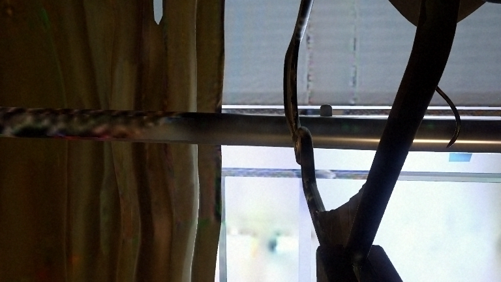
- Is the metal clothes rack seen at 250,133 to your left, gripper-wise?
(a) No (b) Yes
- (b)
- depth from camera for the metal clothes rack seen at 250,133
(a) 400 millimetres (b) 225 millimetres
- (a)
